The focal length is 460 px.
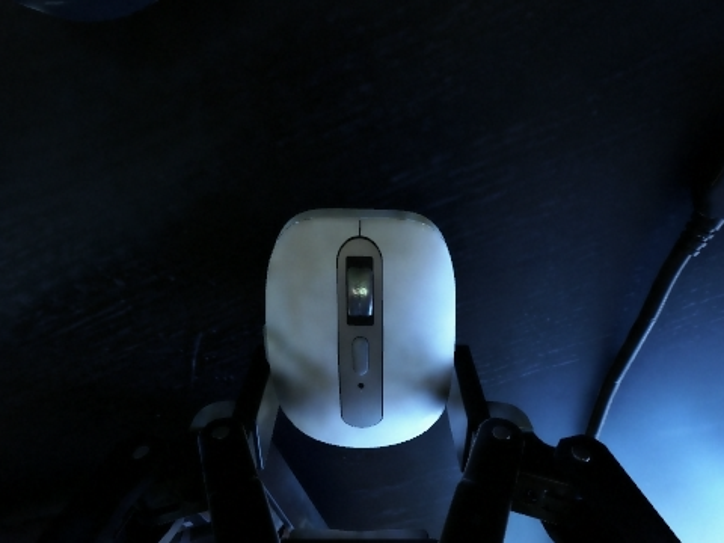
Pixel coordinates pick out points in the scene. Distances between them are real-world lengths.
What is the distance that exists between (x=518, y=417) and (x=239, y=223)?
112 millimetres

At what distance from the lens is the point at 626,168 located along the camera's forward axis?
151 millimetres

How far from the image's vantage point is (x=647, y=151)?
147 mm

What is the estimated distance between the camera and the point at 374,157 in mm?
151

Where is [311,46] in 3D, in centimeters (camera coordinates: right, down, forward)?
(-1.4, -6.5, 13.3)

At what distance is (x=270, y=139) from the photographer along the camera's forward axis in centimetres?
14.8

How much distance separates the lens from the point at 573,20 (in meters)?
0.13

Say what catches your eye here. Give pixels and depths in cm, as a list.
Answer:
- white computer mouse (373,380): 13.5 cm

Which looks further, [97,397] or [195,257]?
[97,397]

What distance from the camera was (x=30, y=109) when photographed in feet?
0.47

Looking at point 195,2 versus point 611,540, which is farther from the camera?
point 195,2

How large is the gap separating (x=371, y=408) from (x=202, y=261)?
0.278 feet

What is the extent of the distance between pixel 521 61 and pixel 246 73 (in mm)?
81

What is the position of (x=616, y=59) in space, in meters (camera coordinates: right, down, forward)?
(0.074, -0.062, 0.133)

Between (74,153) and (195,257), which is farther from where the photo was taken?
(195,257)

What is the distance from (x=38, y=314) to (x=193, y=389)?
7.0cm

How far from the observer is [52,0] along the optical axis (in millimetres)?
95

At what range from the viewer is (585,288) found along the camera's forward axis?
0.583 ft
